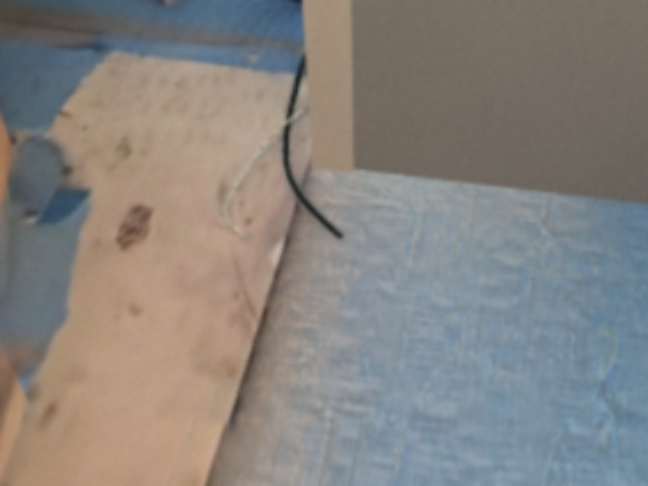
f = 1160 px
the surface at (552, 44)–the surface at (626, 69) distance = 0.10 m
far object the surface at (294, 104) vs the surface at (626, 69) = the surface at (294, 104)
range to the surface at (394, 56) = 1.41 m
